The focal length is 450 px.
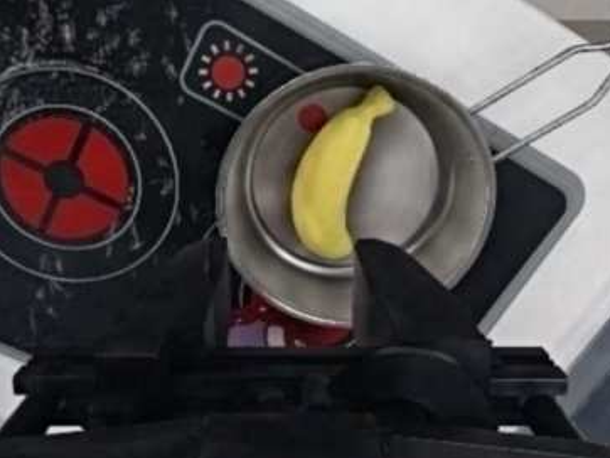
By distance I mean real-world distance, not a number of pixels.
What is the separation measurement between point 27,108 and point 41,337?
0.10 m

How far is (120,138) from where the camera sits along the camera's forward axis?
17.4 centimetres

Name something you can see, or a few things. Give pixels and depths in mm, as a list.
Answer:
- yellow banana (337,162): 162 mm

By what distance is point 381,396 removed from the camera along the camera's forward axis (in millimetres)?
77

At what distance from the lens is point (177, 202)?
187 millimetres

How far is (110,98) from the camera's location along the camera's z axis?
168 mm

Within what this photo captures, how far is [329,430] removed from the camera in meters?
0.07

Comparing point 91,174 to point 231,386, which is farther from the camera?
point 91,174

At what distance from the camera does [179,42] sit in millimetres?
160

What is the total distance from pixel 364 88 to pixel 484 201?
6.0 centimetres

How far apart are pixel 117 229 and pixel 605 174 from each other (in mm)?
209

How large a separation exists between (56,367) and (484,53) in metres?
0.17

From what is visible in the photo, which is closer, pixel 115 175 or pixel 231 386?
pixel 231 386

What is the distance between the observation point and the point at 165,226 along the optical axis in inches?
7.52

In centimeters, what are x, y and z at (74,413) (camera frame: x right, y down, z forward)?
(-4.2, 3.2, 8.8)

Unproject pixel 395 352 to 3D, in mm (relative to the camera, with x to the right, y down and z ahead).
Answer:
(14, 18, 75)

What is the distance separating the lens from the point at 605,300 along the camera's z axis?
0.22 metres
